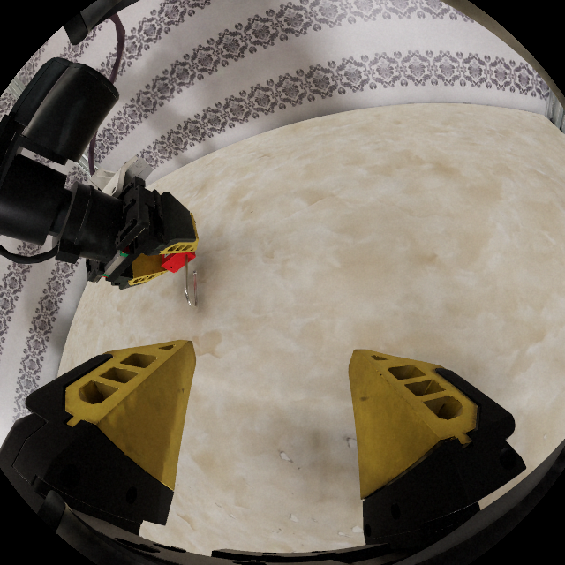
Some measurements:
Looking down the gripper's axis, the fingertips are behind the red padlock by 152 millimetres.
Relative to the gripper, the red padlock is on the left.
In this image, the surface at <290, 315> sits on the gripper's right.
I can touch the surface at <106, 240> with my fingertips by moving 131 millimetres to the left, 36 millimetres up and 67 millimetres forward.
With the gripper as reference, the surface at <508, 269> sits to the right.
Moving straight along its axis, the tool tip reaches the level of the surface at <290, 315> after 89 millimetres.
Along the gripper's pointing direction, the surface at <508, 269> lies ahead of the fingertips by 48 millimetres.
The gripper's vertical error to the surface at <508, 269>, expressed in its own frame, is 23 millimetres up.
